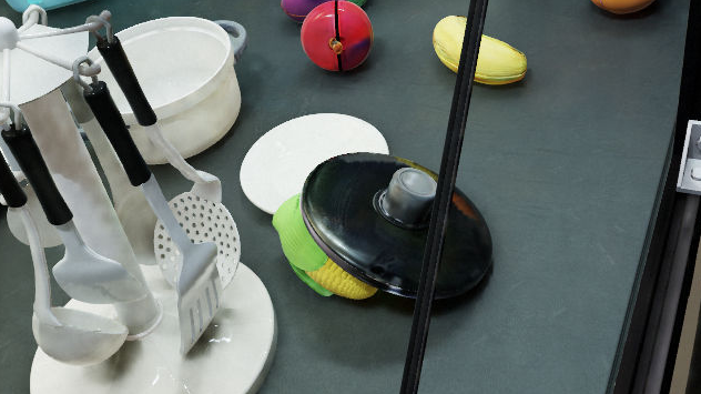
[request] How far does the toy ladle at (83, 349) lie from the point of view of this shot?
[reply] Roughly 0.399 m
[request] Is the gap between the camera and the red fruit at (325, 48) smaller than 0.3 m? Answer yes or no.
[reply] No
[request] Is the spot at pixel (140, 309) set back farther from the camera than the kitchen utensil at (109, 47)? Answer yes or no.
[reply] Yes
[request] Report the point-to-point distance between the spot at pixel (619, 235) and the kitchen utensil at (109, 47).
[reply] Roughly 0.292 m
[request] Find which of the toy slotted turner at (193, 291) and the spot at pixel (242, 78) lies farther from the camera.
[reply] The spot at pixel (242, 78)
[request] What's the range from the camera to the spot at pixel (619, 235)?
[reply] Roughly 0.467 m
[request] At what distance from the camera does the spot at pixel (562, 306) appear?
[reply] Roughly 0.439 m
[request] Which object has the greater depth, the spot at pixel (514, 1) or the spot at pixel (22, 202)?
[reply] The spot at pixel (514, 1)
